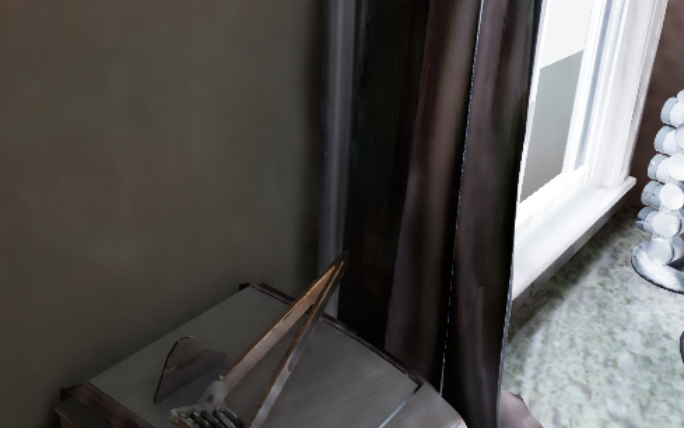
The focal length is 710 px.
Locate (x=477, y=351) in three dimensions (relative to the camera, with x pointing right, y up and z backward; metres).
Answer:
(0.151, -0.154, -0.784)

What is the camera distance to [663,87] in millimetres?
1458

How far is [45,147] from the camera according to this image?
42.2 centimetres

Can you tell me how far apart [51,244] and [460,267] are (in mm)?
443

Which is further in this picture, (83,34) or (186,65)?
(186,65)

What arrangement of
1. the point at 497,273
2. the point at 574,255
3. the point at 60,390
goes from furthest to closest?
1. the point at 574,255
2. the point at 497,273
3. the point at 60,390

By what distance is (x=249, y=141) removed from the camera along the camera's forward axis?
21.91 inches

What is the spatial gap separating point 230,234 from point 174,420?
7.47 inches

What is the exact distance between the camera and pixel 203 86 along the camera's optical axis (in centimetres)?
50.1

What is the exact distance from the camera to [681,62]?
1418 mm

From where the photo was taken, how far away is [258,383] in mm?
476

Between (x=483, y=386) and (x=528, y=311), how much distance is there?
0.434 meters

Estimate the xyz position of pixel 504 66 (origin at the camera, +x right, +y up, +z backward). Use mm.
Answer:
(163, 149, -701)

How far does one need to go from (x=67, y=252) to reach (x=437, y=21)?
1.170 feet

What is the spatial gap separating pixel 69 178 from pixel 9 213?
0.133ft

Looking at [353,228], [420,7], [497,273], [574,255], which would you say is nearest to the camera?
[420,7]

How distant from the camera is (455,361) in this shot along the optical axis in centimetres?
78.8

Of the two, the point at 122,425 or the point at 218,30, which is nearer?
the point at 122,425

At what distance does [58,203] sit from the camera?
17.33 inches

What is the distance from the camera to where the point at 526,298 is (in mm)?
1217

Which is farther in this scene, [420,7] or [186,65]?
[420,7]

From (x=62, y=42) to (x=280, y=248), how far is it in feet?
0.908

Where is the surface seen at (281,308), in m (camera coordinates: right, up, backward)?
(-0.046, -0.073, -0.551)
